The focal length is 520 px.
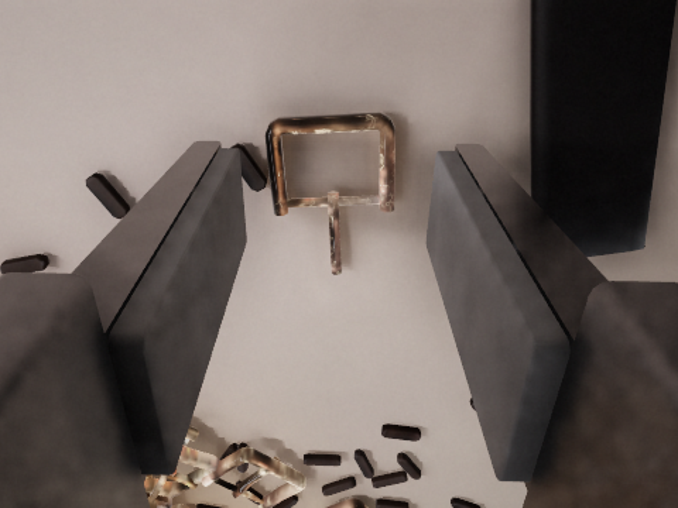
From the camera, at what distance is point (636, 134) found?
0.094 m

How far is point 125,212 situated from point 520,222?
3.06 inches

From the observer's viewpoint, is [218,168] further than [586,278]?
Yes

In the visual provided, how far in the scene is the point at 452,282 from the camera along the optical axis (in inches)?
2.79

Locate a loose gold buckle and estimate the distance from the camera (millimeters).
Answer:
[387,201], 101 millimeters

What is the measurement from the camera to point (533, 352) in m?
0.043

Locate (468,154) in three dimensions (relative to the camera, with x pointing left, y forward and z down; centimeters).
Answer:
(-2.0, 8.0, -1.5)

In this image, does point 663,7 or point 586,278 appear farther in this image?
point 663,7

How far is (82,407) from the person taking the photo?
0.038 meters

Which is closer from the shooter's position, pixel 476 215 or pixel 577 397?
pixel 577 397

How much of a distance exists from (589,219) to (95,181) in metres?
0.096

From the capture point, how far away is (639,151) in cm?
9.5

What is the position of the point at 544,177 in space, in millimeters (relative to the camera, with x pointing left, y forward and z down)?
(-38, 98, -14)

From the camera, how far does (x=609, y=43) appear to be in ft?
0.282

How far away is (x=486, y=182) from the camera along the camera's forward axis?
0.070m

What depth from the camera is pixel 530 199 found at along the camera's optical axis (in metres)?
0.066

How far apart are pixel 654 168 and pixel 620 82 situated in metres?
0.019
